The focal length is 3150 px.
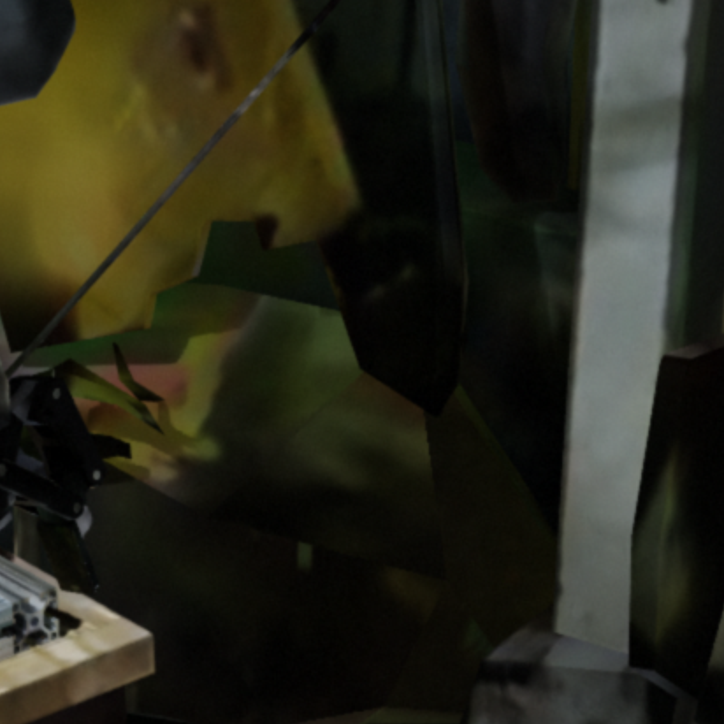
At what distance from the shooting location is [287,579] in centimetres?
334.3

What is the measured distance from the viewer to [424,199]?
124.71 inches

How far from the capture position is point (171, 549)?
11.004ft

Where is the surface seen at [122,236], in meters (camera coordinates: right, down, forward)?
(-0.256, -0.134, 3.352)

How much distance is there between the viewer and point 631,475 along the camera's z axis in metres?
2.928

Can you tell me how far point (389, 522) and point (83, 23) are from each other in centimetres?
62.5

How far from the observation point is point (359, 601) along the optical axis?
3.353 meters

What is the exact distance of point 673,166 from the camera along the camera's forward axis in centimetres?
280.0

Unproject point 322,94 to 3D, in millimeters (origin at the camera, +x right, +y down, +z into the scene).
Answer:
(-40, -274, 3216)

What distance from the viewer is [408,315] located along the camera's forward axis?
125.49 inches

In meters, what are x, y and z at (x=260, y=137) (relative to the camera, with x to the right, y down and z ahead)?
(-0.105, -0.232, 3.256)

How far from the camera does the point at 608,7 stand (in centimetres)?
278.4

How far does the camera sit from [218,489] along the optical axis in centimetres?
335.1
